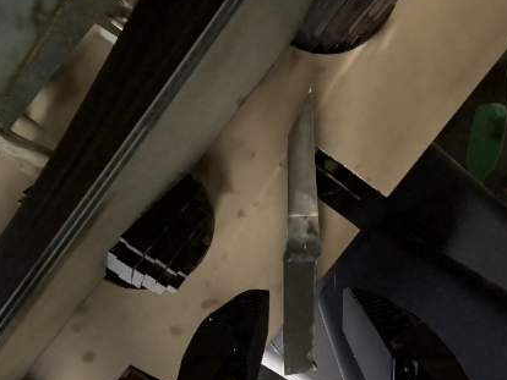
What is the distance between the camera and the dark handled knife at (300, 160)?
Depth: 159 mm.
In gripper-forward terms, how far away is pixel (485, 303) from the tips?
41 mm from the fingertips.
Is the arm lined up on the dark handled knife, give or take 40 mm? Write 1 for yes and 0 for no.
0
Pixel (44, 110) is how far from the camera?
The camera is 157 mm from pixel (44, 110).
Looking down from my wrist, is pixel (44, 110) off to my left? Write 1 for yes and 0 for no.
1
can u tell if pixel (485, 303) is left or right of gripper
I'd say right.
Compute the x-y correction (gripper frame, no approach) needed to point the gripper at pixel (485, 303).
It's 139 mm right and 20 mm down.
